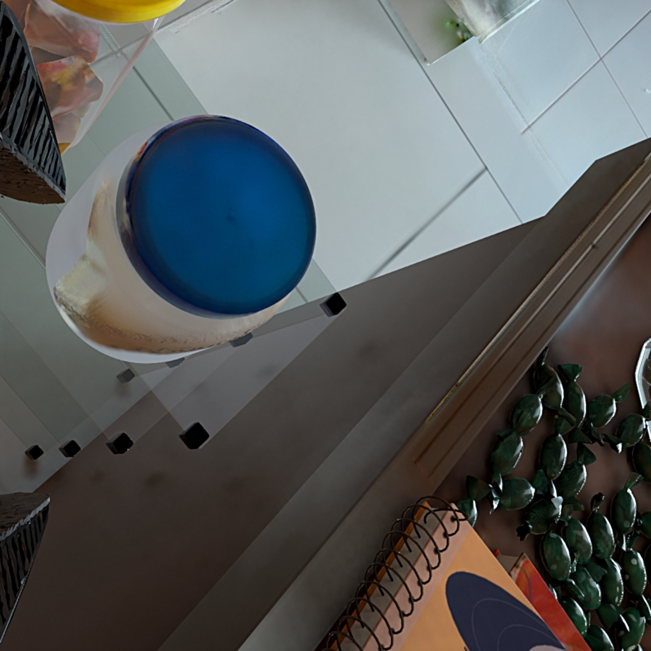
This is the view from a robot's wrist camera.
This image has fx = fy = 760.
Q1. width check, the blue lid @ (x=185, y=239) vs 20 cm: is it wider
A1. no

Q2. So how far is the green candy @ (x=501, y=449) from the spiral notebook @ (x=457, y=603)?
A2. 10.0 cm

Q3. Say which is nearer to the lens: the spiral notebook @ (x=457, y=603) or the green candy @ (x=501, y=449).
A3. The spiral notebook is closest.

